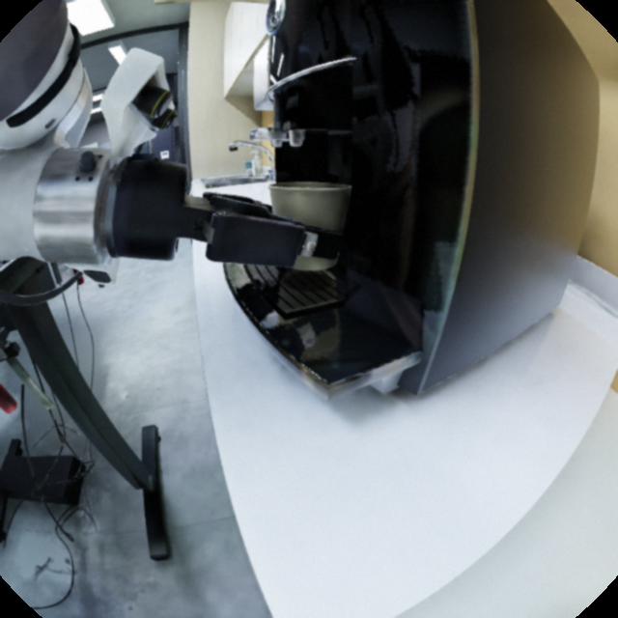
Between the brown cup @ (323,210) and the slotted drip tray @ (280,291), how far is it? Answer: Roughly 7.0 cm.
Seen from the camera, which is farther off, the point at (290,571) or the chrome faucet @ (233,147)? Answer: The chrome faucet @ (233,147).
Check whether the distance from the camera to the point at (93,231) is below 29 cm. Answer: Yes.
